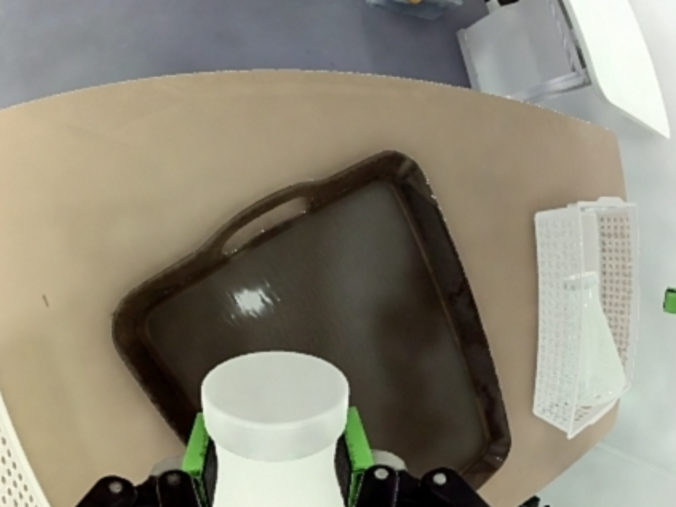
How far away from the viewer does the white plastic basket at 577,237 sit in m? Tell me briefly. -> The camera is 0.370 metres from the white plastic basket at 577,237.
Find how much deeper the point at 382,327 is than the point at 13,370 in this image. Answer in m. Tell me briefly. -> That's about 0.129 metres.
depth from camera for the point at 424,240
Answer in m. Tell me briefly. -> The depth is 0.349 metres.
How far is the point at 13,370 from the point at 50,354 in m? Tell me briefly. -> Looks like 0.039 metres.
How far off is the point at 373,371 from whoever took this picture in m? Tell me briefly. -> 0.328 metres or so.
